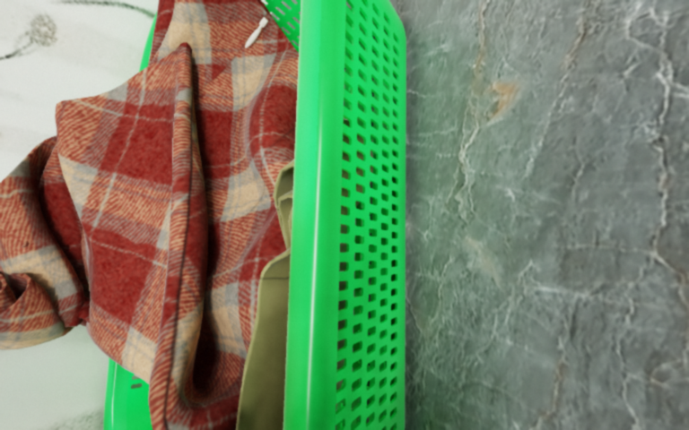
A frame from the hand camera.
Input: how far away is the green plastic basket near (x=310, y=245) from the camera in this shot
Use m. A rough figure will do.
Output: About 0.09 m.
Input: Tell me whether pixel (x=504, y=194) is closer to the camera than pixel (x=11, y=126).
Output: Yep.
Input: Give me the depth of pixel (x=309, y=64). Use m. A rough figure will do.
Output: About 0.10 m.
Input: Could you estimate how far pixel (x=212, y=195) is from the camera? Use m. A rough figure will do.
Output: About 0.22 m.
Input: If I'm looking through this camera, how far away is pixel (x=179, y=31)? Use m. A rough figure will do.
Output: About 0.21 m.
Input: Please tell me the depth of pixel (x=190, y=427) as seen from the camera. Use m. A rough figure will do.
Output: About 0.12 m.
